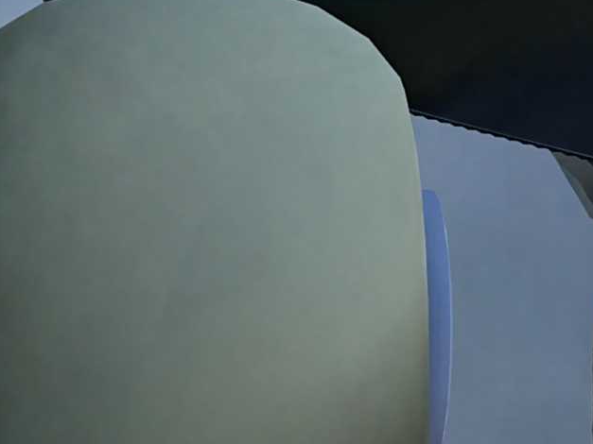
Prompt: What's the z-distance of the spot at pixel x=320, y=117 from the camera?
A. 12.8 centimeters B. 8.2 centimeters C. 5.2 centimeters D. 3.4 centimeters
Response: B.

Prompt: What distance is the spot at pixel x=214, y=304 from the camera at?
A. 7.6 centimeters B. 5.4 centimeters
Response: A.

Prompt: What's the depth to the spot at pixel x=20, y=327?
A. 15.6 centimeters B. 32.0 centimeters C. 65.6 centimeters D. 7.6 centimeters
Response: D.

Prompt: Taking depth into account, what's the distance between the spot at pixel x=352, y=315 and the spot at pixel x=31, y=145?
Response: 2.0 centimeters

